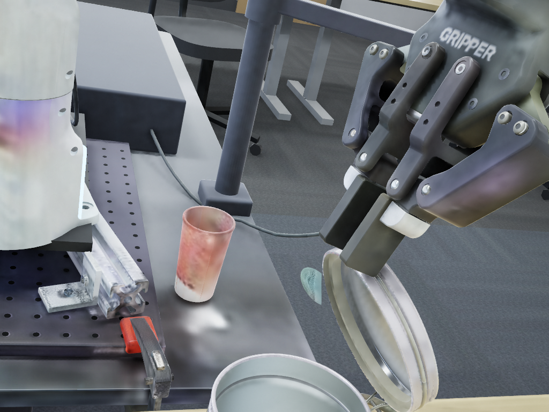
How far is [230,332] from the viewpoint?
2.268 ft

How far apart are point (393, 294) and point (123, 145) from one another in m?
0.736

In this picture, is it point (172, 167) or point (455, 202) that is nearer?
point (455, 202)

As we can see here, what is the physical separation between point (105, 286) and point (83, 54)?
552 mm

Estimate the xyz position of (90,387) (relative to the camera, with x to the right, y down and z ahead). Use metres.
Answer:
(-0.157, 0.154, 0.582)

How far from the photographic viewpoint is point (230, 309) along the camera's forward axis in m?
0.725

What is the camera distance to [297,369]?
1.344 feet

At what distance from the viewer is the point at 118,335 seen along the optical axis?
24.76 inches

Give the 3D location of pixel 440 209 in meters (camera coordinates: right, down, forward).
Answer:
(0.070, 0.001, 0.287)

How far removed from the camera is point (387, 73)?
0.349 metres

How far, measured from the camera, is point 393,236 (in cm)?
32.1

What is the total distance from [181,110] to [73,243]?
391 millimetres

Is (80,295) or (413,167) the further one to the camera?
(80,295)

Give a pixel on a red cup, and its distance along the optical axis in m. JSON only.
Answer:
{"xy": [202, 250], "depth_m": 0.685}

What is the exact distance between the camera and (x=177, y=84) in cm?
105.1

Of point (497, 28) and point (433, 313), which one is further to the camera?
point (433, 313)

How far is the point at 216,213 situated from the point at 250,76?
206 millimetres

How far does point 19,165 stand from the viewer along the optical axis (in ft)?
1.982
